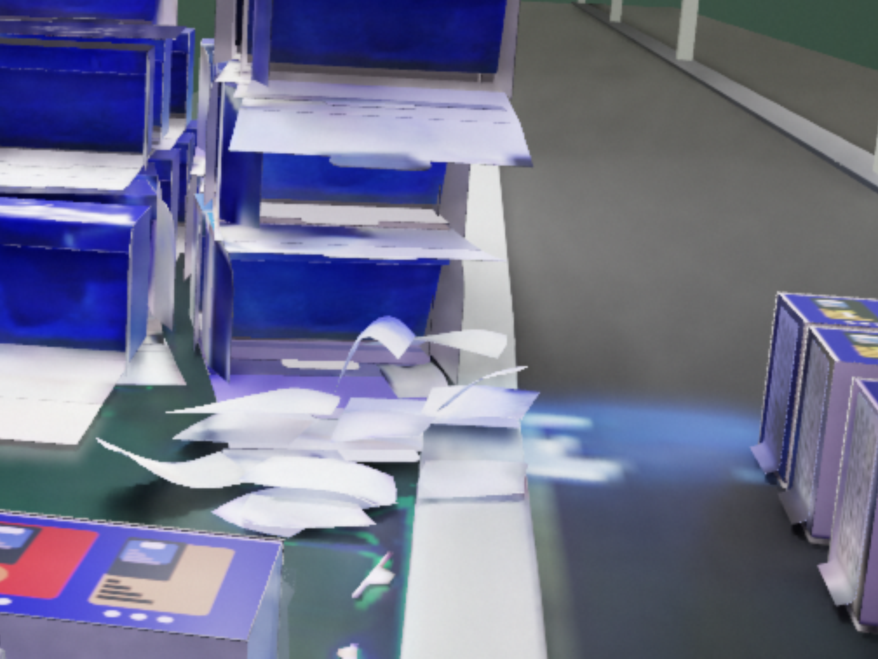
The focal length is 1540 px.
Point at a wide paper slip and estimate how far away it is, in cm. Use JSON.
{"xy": [342, 482], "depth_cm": 61.1}
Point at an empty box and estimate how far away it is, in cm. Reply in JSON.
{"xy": [94, 93], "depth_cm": 100.4}
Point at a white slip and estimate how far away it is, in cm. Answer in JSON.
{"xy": [297, 403], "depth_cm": 65.9}
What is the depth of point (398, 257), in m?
0.677
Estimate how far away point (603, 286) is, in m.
1.057
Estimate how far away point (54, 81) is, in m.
1.001
